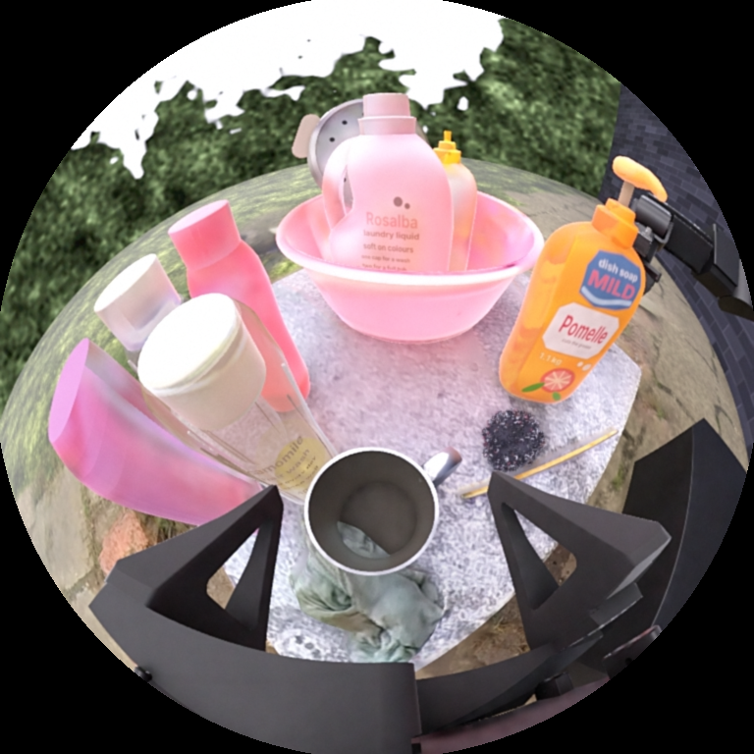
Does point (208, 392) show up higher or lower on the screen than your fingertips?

Higher

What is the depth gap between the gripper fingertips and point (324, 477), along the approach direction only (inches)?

2.0

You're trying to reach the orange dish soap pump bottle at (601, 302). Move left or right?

right

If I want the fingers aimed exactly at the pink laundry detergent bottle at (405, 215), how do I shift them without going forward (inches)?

1.3 right, then 6.5 up

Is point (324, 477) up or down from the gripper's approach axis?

down

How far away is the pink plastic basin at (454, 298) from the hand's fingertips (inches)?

7.6

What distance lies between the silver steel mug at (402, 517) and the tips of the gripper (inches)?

5.5

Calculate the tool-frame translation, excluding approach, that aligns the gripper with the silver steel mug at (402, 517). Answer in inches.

0.8 right, then 4.4 down

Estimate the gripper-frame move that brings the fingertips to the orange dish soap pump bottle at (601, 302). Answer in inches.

6.8 right, then 3.4 up, then 2.8 forward

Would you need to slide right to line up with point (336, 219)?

No

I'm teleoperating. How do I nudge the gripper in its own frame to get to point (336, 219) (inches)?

1.9 left, then 6.9 up, then 10.5 forward

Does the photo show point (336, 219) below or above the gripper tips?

Above

